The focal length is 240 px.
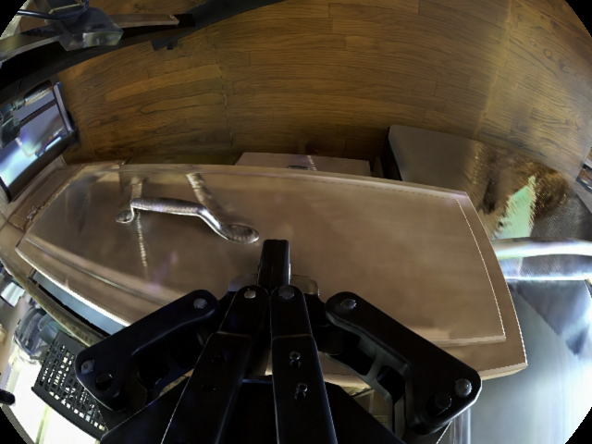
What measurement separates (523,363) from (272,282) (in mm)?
153

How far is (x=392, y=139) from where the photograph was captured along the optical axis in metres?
0.708

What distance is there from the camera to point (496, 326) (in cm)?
9.5

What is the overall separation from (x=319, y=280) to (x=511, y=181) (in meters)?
0.737

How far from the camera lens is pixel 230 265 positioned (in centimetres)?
13.3

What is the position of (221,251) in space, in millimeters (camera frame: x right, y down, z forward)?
(-45, 18, 141)

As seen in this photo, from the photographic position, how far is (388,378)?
6.7 centimetres

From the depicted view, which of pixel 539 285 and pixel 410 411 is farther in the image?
pixel 539 285

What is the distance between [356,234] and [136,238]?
0.506 feet

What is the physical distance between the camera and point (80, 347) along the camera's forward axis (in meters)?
0.260

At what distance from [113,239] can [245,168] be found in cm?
12.9

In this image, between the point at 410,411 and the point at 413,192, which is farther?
the point at 413,192

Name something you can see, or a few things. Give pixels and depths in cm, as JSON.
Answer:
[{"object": "brown cabinet door", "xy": [63, 174], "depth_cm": 100.7}, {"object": "dark grey cutlery basket", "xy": [64, 341], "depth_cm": 24.7}]

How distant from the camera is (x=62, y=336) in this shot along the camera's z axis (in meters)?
0.251

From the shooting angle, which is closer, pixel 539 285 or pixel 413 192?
pixel 413 192

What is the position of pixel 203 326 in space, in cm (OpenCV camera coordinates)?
(-3.2, 3.6, 7.4)

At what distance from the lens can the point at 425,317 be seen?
10.6cm

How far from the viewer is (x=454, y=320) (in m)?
0.102
